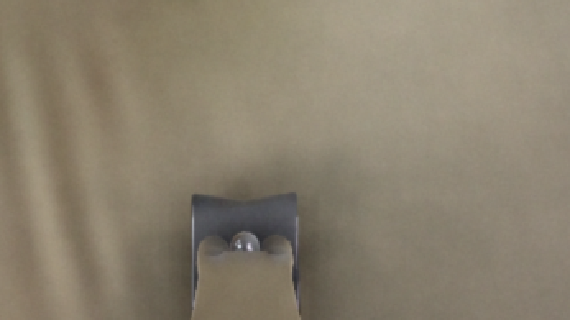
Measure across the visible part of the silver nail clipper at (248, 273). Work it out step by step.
Physical span ≈ 1.0 cm
Endpoints: (190, 273), (298, 273)
Span in pixels = 298 - 190 = 108 px
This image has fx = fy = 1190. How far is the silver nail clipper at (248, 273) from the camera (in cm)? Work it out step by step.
Depth = focal length * physical span / span in pixels = 1190 * 1.0 / 108 = 11.0 cm
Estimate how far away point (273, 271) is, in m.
0.10
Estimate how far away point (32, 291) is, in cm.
12.4
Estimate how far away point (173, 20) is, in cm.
13.6
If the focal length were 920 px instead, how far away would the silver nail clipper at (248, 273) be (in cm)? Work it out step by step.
Depth = focal length * physical span / span in pixels = 920 * 1.0 / 108 = 8.5 cm
